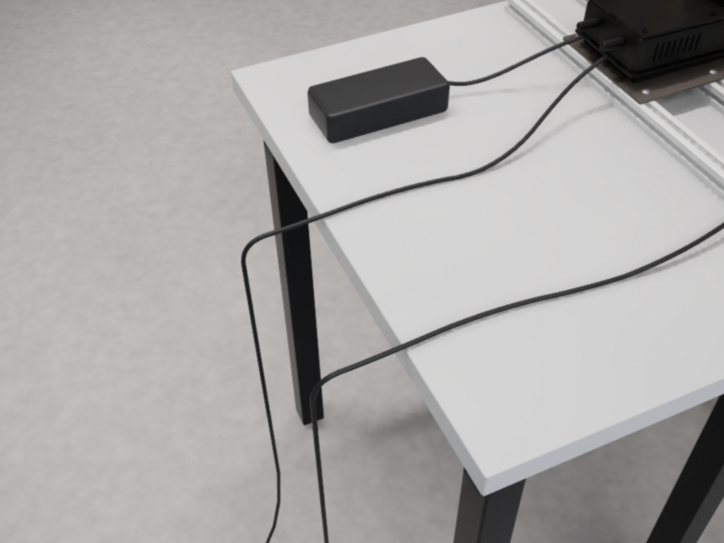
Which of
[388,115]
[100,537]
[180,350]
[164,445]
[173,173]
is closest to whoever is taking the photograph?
[388,115]

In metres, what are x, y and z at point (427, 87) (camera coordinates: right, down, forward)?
(0.063, -0.176, 0.810)

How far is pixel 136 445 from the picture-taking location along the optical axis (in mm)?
1277

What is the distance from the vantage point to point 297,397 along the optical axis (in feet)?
4.16

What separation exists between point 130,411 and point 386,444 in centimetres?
40.8

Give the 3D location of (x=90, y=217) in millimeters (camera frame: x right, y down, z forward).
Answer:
(-531, -106, 1642)

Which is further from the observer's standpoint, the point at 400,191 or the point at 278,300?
the point at 278,300

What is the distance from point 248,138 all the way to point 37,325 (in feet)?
2.01

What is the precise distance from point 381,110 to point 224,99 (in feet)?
3.90

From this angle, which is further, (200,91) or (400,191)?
(200,91)

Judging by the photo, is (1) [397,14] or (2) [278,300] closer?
(2) [278,300]

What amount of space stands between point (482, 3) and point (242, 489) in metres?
1.49

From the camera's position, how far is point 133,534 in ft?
3.85

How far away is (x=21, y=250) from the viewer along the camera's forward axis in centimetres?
158.1

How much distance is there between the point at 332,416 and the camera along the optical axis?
1.31m

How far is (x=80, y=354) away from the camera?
4.600 feet

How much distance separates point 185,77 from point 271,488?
1.12 m

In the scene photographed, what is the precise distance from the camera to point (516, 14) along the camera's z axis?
955 millimetres

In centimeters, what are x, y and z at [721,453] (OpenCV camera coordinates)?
(33.7, 17.1, 79.4)

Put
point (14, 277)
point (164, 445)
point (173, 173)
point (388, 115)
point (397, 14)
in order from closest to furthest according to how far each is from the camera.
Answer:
point (388, 115), point (164, 445), point (14, 277), point (173, 173), point (397, 14)

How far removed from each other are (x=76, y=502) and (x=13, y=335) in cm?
36.6

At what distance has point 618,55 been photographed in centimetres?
82.3

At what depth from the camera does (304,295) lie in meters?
1.10
